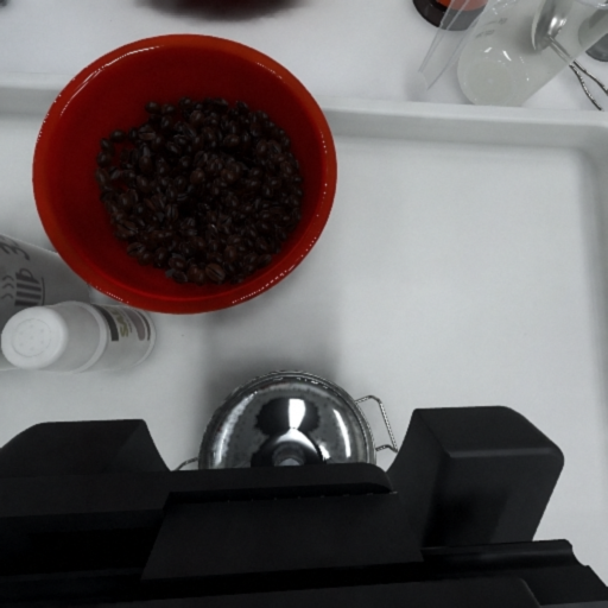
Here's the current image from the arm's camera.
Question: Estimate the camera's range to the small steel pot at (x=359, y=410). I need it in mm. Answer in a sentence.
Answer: The image puts the small steel pot at (x=359, y=410) at a depth of 157 millimetres.

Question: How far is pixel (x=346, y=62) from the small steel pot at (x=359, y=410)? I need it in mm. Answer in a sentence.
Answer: Taking depth into account, pixel (x=346, y=62) and the small steel pot at (x=359, y=410) are 273 millimetres apart.

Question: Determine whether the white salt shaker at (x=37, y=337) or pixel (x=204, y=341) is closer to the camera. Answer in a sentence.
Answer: Depth-wise, of the white salt shaker at (x=37, y=337) and pixel (x=204, y=341), the nearer is the white salt shaker at (x=37, y=337).

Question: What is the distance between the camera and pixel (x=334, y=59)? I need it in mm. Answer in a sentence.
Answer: Along the camera's viewing axis, pixel (x=334, y=59) is 230 millimetres out.

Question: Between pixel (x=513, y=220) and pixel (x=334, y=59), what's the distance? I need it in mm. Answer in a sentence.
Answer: The direct distance between pixel (x=513, y=220) and pixel (x=334, y=59) works out to 197 millimetres.

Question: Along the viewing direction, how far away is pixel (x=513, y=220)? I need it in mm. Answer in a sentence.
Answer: In camera coordinates, pixel (x=513, y=220) has a depth of 218 millimetres.

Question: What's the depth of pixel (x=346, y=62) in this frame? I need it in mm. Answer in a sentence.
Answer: From the lens, pixel (x=346, y=62) is about 230 millimetres away.

